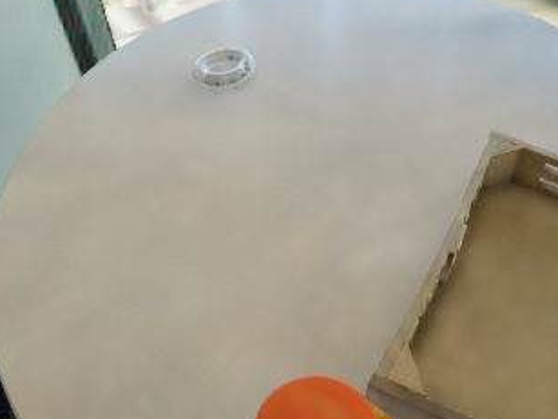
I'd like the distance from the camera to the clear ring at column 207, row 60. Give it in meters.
0.600m
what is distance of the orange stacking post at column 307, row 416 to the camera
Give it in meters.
0.139m
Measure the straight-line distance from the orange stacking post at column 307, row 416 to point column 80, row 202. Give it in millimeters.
412mm
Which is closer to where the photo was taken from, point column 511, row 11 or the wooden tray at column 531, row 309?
the wooden tray at column 531, row 309
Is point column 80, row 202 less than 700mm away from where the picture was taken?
yes
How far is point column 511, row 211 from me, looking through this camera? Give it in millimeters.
413mm
